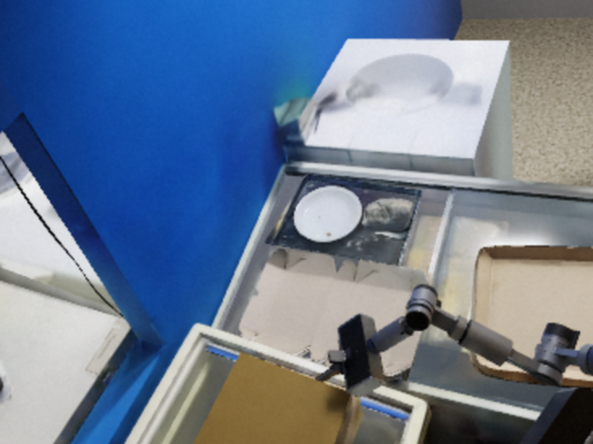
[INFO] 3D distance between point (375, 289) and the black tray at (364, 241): 0.6 feet
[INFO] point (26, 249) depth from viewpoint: 7.4 feet
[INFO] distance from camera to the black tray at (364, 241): 6.6 feet
